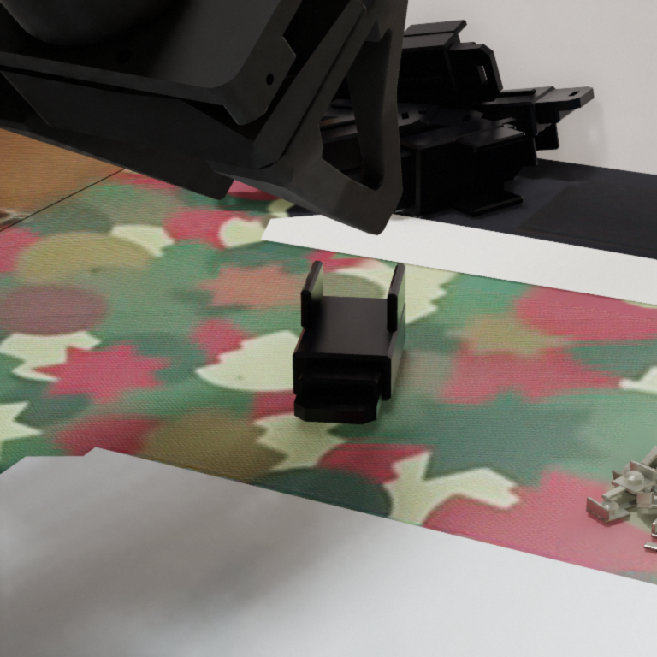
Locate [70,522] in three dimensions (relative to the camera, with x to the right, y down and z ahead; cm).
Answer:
(-6.3, 4.8, 41.5)

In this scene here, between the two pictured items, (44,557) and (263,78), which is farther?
(44,557)

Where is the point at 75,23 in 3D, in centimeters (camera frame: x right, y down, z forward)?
(-5.3, -6.4, 35.7)

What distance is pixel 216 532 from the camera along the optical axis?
410 millimetres

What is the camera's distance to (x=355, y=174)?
0.632 m

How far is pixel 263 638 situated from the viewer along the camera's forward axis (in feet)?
1.204

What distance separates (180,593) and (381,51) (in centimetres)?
13.5

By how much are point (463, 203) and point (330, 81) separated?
0.883ft

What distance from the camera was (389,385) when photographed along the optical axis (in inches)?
18.70

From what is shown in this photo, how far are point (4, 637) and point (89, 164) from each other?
0.349 meters

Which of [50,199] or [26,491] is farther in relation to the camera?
[50,199]

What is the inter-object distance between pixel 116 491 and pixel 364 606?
0.272 ft

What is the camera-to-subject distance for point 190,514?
41.8cm

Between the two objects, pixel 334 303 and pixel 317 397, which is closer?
pixel 317 397

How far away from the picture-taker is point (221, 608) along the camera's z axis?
37.8 centimetres

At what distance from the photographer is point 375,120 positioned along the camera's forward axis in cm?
41.5

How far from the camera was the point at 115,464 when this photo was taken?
443 mm
